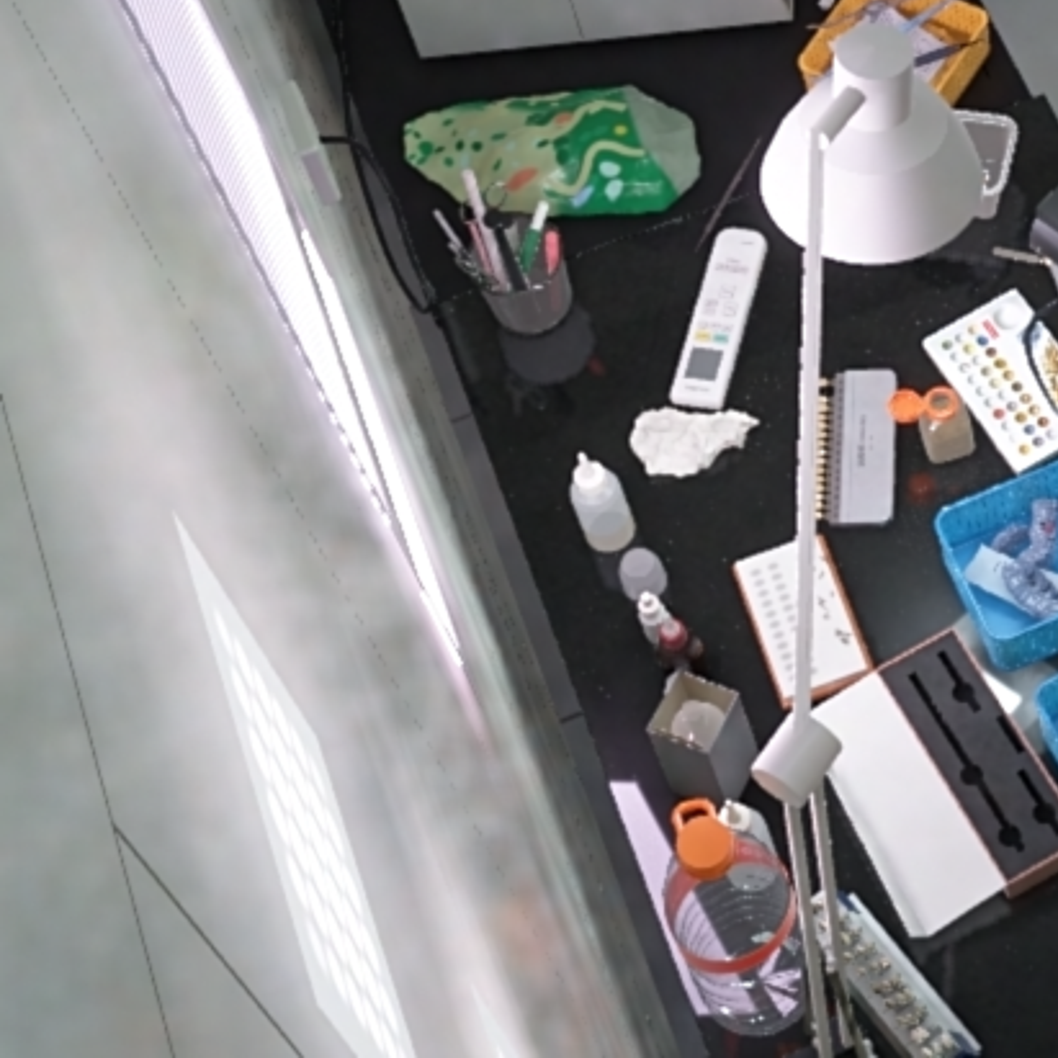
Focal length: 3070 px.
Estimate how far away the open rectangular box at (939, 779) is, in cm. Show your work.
True size: about 20.6 cm
Endpoints: (876, 669), (1001, 888)
Size in the image = sqrt((1001 - 876)^2 + (888 - 669)^2) = 252 px
Distance = focal length * true size / size in the image = 3070 * 20.6 / 252 = 251.0 cm
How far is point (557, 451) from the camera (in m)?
2.61
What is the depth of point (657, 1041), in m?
2.73
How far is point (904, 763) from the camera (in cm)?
238.8
